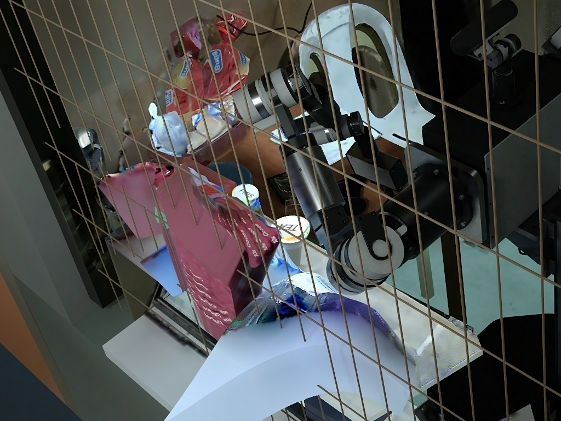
<question>From where the camera sits, does pixel (383,40) lie nearer than pixel (198,308)?</question>
<answer>no</answer>
<question>In terms of distance to the camera, which is greater: pixel (496,397) or pixel (224,336)? Reply in plain English.</question>
<answer>Comparing how far pixel (496,397) and pixel (224,336) are from the camera, the farther is pixel (496,397).</answer>
<question>Where along the depth axis is pixel (280,148), counting from the camera? Reply in plain English.</question>
<answer>Pixel (280,148) is at a depth of 7 ft.</answer>
<question>Pixel (353,83) and pixel (230,265): which of them is farther from the lens? Reply in plain English.</question>
<answer>Given pixel (353,83) and pixel (230,265), the farther one from the lens is pixel (353,83).</answer>
<question>Length of the straight line joining pixel (496,397) and pixel (280,148)? Reply in plain English.</question>
<answer>The distance from pixel (496,397) to pixel (280,148) is 3 ft.</answer>
